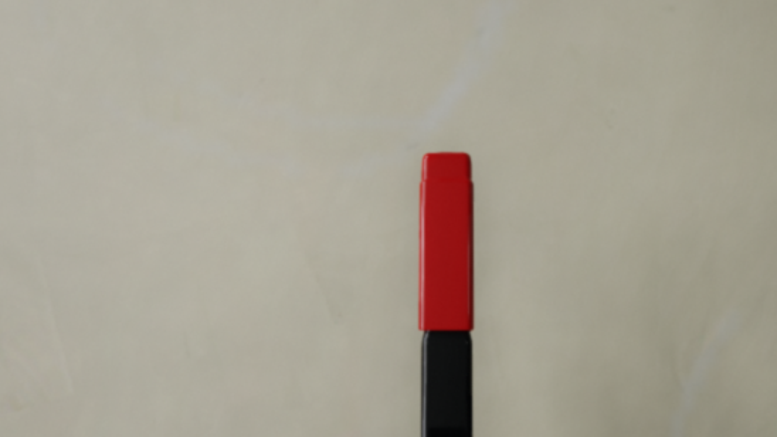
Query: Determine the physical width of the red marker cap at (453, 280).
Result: It measures about 11 mm.
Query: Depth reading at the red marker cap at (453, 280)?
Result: 107 mm, roughly.
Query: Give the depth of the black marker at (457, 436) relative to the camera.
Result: 105 mm, roughly.
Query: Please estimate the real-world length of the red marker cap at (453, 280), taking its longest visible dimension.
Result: I make the red marker cap at (453, 280) about 35 mm.
